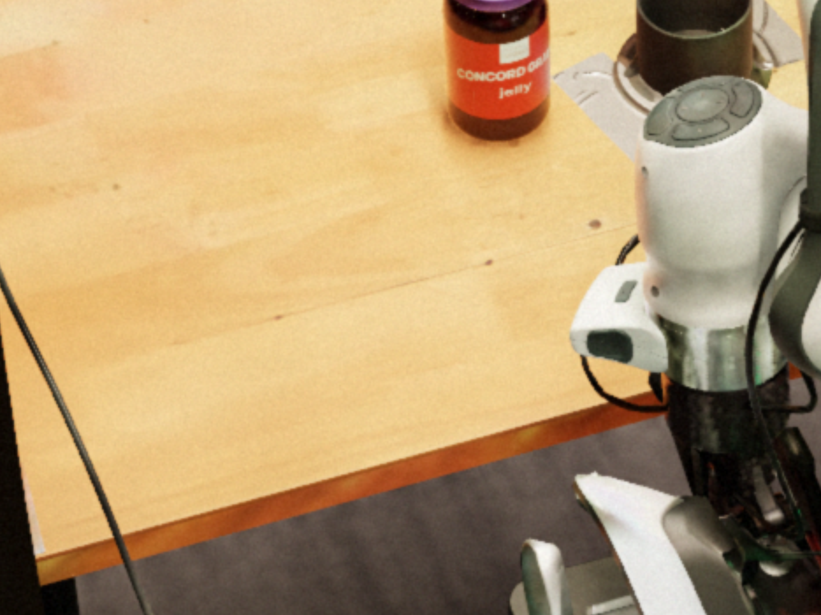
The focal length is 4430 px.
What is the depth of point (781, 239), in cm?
253.1
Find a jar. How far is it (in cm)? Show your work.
Pixel: (480, 76)
Opposite edges: (444, 64), (549, 62)
Span in pixels = sqrt((549 - 444)**2 + (64 - 62)**2) = 105 px
Actual span ~ 7.1 cm
Distance from the camera = focal length * actual span / span in pixels = 4430 * 7.1 / 105 = 299.6 cm
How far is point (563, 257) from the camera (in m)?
2.93
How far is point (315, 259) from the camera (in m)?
2.94
